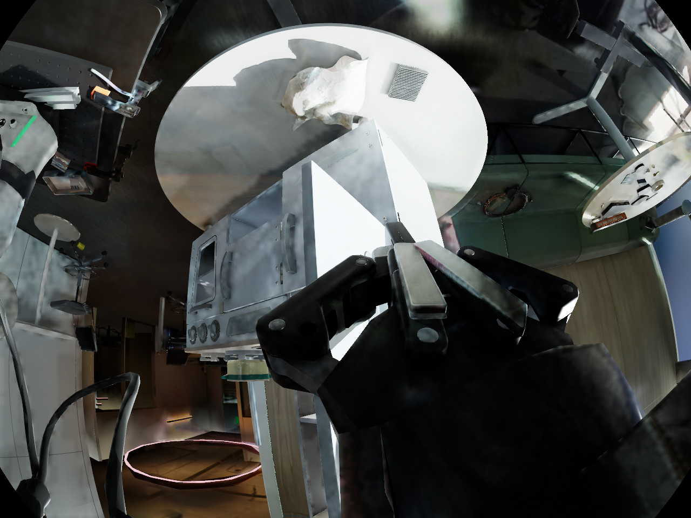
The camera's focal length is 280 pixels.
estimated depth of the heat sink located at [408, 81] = 19 inches.
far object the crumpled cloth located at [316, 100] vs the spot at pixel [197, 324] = The spot at pixel [197, 324].
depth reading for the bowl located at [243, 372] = 26 inches.
